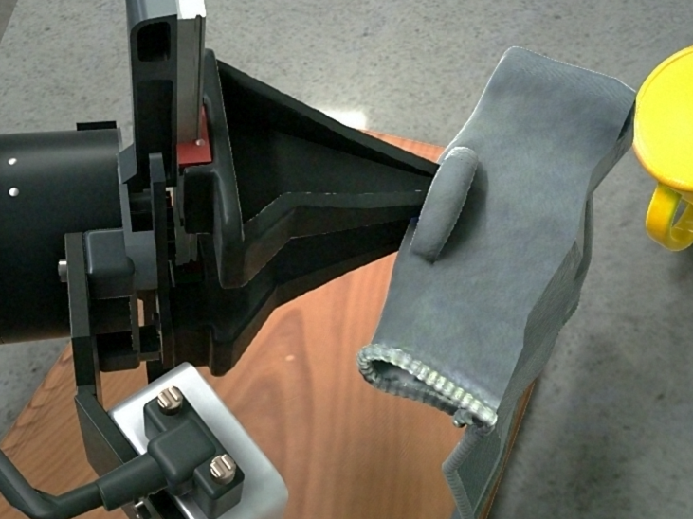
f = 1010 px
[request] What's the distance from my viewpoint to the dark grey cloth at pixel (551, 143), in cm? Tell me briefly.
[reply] 31.3 centimetres or so.
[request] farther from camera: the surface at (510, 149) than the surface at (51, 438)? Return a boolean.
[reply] False
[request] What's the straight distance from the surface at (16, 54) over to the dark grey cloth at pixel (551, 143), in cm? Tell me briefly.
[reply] About 46.1 centimetres, straight-line.
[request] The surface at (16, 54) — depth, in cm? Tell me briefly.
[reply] 66.4 centimetres or so.
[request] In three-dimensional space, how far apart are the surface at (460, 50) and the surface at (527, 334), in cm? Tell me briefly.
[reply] About 35.1 centimetres apart.
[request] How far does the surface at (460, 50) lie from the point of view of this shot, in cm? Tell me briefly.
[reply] Roughly 62.5 centimetres.
